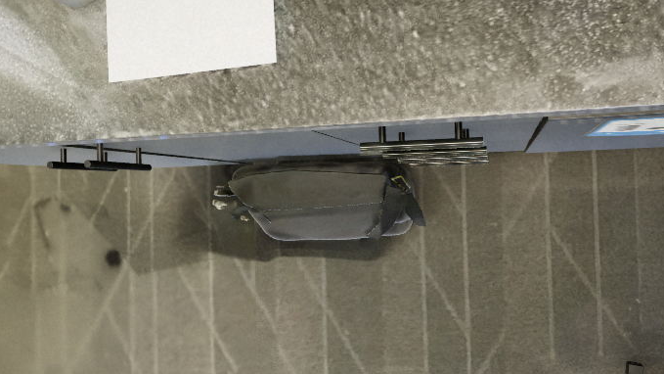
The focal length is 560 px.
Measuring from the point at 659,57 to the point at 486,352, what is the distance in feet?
3.360

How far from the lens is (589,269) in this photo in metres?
1.319

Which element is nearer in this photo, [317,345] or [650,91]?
[650,91]

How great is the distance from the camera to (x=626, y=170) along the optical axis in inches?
51.12

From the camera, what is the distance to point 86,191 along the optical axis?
175.0 centimetres

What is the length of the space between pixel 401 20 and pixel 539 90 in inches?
6.31

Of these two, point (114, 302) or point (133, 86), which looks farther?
point (114, 302)

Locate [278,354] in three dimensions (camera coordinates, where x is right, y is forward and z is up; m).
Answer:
(-0.149, 1.550, -0.467)

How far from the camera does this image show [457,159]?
0.944m

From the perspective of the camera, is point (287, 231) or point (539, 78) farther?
point (287, 231)

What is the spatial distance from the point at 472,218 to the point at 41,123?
1.009m

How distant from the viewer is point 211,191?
1.621 metres

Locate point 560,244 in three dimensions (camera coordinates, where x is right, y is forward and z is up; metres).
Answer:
(0.555, 1.338, -0.139)

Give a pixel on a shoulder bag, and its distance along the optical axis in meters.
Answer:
[288, 202], 1.305 meters

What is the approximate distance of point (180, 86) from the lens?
66.6 cm

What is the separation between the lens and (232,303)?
5.236ft

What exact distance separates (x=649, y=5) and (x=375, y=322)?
43.48 inches

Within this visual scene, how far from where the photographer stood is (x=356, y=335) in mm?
1485
